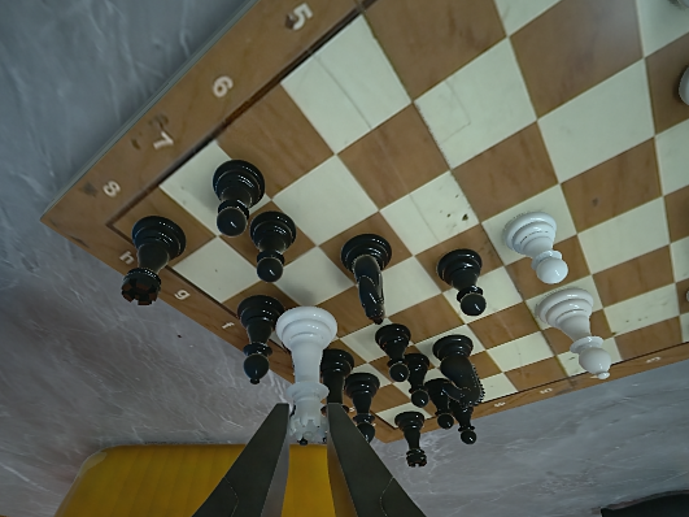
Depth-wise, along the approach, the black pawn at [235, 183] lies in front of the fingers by 31 millimeters.
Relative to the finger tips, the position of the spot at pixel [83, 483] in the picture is lower.
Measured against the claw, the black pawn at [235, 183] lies left.
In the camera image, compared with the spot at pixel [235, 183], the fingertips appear lower.
